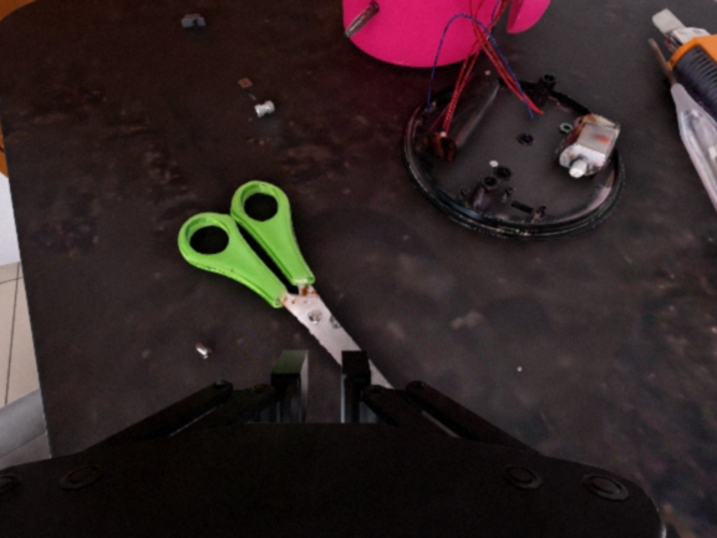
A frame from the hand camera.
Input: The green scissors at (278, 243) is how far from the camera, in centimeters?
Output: 16.6
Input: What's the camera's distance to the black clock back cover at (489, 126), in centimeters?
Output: 21.3
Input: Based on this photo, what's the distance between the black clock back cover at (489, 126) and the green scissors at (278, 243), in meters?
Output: 0.139
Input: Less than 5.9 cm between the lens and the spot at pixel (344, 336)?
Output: no
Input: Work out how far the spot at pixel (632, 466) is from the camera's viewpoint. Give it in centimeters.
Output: 13.6
